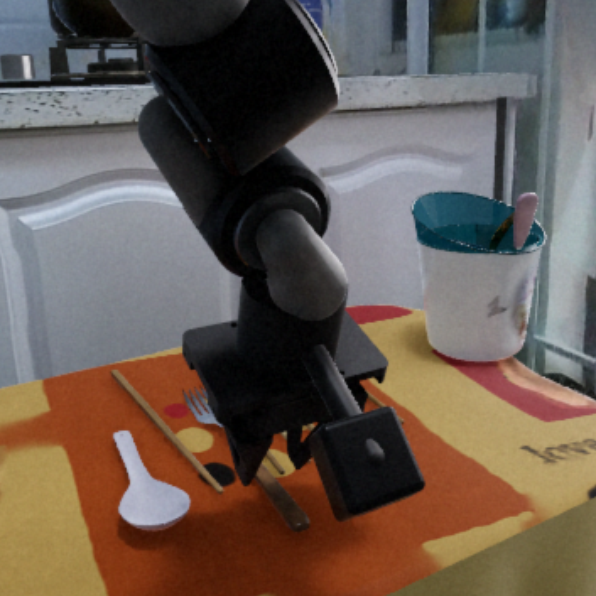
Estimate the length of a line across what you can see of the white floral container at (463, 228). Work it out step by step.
Actual size ~ 10.4 cm
Opposite edges: (420, 276), (535, 276)
Size in the image = 535 - 420 = 115 px
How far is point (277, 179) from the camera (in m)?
0.289
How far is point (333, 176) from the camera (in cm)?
104.4
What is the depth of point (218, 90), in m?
0.252
